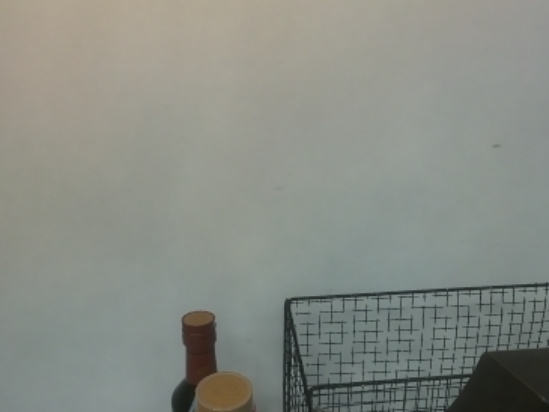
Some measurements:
The 3D distance between the spot at pixel [56, 293] and the spot at pixel [134, 151] comes to 19 cm.
In this image, the depth of the spot at pixel [121, 161] is roughly 35 cm.
Measured from the camera, the spot at pixel [56, 293] is 35 cm away.
The spot at pixel [304, 212] is at a depth of 40 cm.
The real-world distance between the spot at pixel [211, 307] and the spot at pixel [456, 50] is approximately 41 cm.
Looking at the spot at pixel [456, 50] and the spot at pixel [238, 406], what sits nearer the lens is the spot at pixel [238, 406].
The spot at pixel [211, 307] sits 39 cm from the camera.
